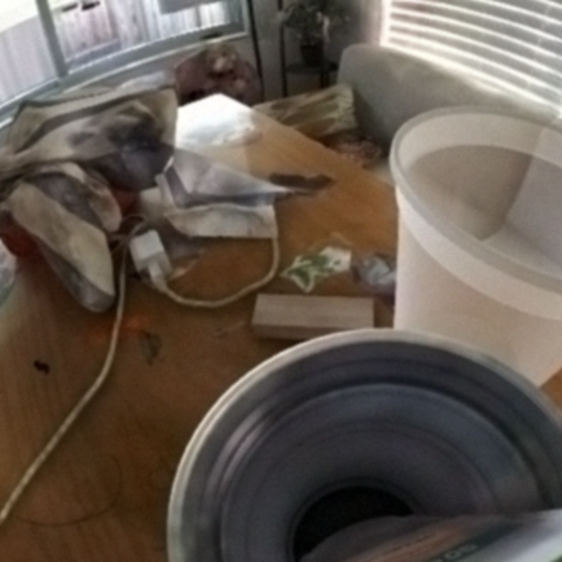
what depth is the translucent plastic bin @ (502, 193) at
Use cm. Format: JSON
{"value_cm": 17.5}
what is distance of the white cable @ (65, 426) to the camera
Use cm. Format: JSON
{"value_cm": 20.1}
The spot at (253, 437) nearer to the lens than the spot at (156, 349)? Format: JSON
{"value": true}
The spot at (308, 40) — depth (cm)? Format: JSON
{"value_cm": 152.4}
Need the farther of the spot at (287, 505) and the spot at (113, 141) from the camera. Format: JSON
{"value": "spot at (113, 141)"}
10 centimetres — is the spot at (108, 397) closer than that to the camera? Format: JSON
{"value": false}
